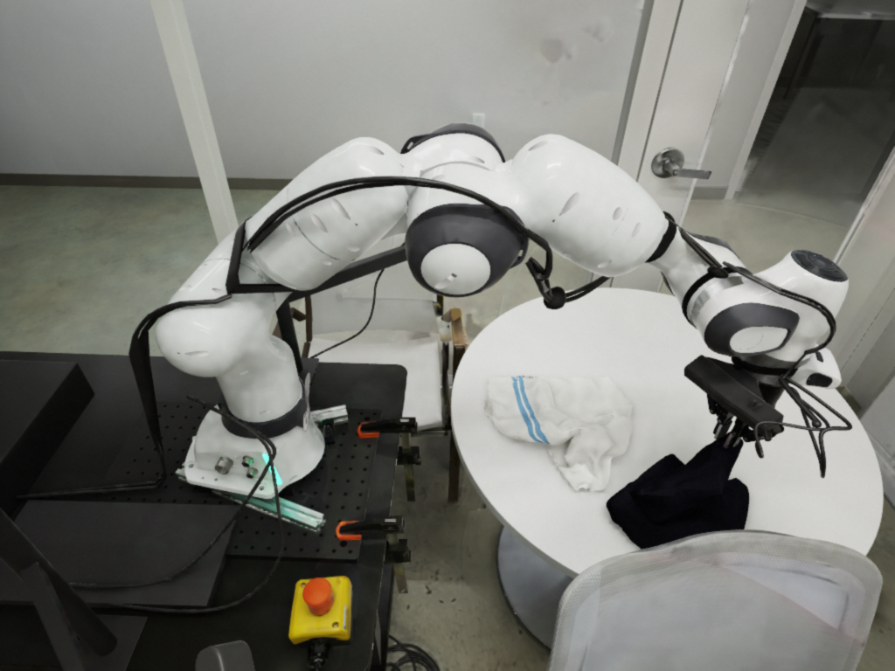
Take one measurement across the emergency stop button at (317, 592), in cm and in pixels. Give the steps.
Actual size ≈ 4.9 cm
Endpoints: (311, 579), (327, 612)
Apparent size = √((327 − 311)² + (612 − 579)²) = 37 px
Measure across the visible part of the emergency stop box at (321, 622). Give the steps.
Actual size ≈ 8.7 cm
Endpoints: (290, 622), (352, 622)
Apparent size = 352 − 290 = 62 px
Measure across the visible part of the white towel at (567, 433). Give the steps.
Actual size ≈ 27.5 cm
Endpoints: (500, 433), (630, 434)
Apparent size = √((630 − 500)² + (434 − 433)²) = 130 px
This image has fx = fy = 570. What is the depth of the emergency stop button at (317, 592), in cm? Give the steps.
Distance from the camera = focal length × actual size / apparent size = 570 × 4.9 / 37 = 75.5 cm
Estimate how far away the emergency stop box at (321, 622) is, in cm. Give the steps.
Distance from the camera = focal length × actual size / apparent size = 570 × 8.7 / 62 = 80.0 cm
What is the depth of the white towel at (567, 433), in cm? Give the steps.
Distance from the camera = focal length × actual size / apparent size = 570 × 27.5 / 130 = 120.6 cm
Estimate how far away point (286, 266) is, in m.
0.63
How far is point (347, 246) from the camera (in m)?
0.61
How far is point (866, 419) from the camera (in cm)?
201.2
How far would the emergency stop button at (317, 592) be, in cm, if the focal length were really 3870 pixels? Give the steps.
Distance from the camera = focal length × actual size / apparent size = 3870 × 4.9 / 37 = 512.5 cm
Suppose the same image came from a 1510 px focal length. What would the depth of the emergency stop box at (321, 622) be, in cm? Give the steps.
Distance from the camera = focal length × actual size / apparent size = 1510 × 8.7 / 62 = 211.9 cm
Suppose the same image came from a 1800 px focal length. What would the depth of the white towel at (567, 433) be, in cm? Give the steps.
Distance from the camera = focal length × actual size / apparent size = 1800 × 27.5 / 130 = 380.8 cm
